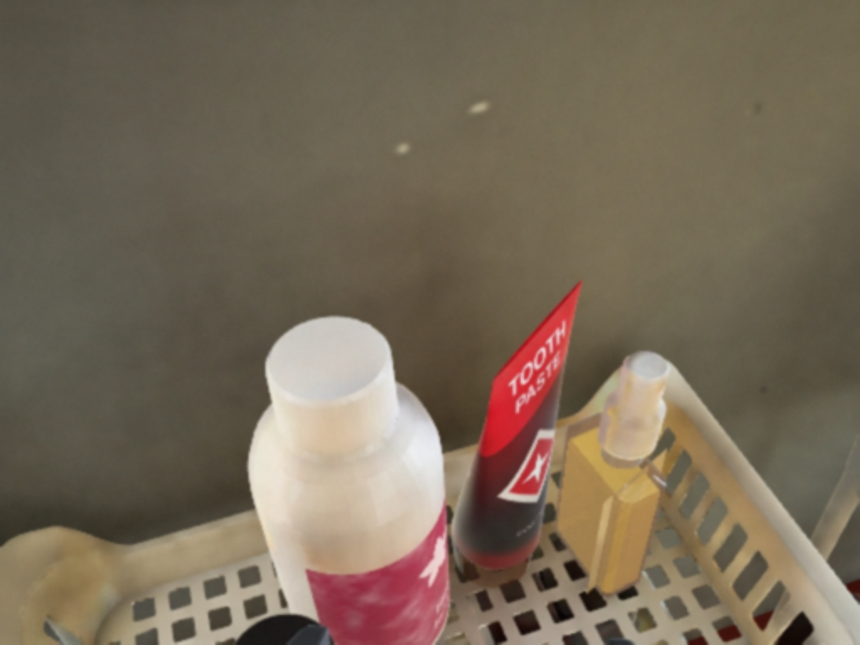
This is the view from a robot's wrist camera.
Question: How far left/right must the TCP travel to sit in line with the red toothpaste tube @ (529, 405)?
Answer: Roughly 0.7 in right.

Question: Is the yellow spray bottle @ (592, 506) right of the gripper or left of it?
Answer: Right, as far as I can tell.

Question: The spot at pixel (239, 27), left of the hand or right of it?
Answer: Should be left.

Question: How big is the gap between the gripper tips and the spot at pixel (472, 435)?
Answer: Around 10.8 in to the spot at pixel (472, 435).

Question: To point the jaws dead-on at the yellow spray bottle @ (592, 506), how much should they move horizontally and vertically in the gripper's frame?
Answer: It's 1.7 in right and 3.6 in down in the gripper's frame.

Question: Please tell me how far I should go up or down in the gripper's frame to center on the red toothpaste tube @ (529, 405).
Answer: Move 1.5 in down.

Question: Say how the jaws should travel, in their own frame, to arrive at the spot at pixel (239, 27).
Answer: In the gripper's frame, the offset from the fingertips to the spot at pixel (239, 27) is 2.6 in left, 2.8 in up and 6.1 in forward.

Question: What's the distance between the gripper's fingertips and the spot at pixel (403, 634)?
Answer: roughly 6.8 in

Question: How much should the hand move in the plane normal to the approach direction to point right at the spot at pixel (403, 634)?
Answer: Aligning the claw with the spot at pixel (403, 634) in the gripper frame takes 0.8 in left and 4.4 in down.

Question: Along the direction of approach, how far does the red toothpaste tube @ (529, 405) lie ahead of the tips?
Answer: Something like 5.9 in.

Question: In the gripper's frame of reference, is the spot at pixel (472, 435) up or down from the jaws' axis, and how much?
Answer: The gripper's vertical error to the spot at pixel (472, 435), expressed in its own frame, is 4.3 in down.

